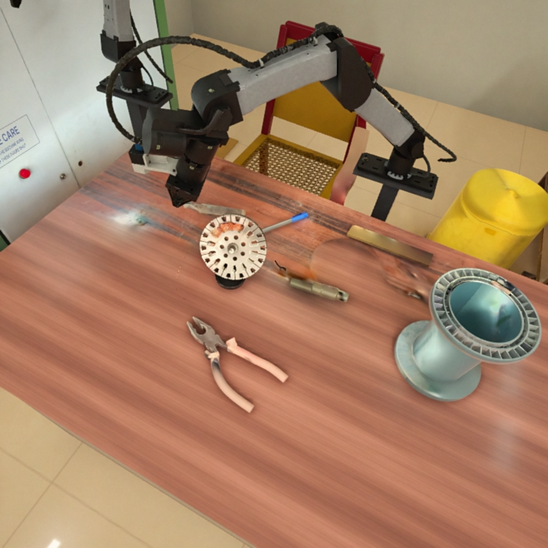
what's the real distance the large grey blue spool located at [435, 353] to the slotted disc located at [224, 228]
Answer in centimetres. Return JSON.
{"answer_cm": 42.0}
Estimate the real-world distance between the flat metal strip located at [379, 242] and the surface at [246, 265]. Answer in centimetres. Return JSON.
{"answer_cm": 30.9}
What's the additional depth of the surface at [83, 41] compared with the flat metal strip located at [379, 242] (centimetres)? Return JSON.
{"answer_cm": 31.3}
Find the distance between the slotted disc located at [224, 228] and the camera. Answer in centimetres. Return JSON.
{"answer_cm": 70.3}
